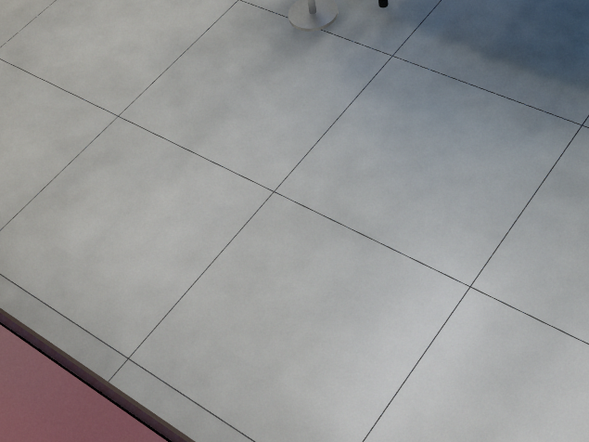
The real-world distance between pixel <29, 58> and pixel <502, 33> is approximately 1.52 m.
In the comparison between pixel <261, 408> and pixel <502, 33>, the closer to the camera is pixel <261, 408>.
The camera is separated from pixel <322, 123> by 2.52 m.
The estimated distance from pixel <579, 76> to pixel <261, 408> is 1.30 m.
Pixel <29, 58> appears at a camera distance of 2.89 m.
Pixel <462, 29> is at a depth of 2.67 m.
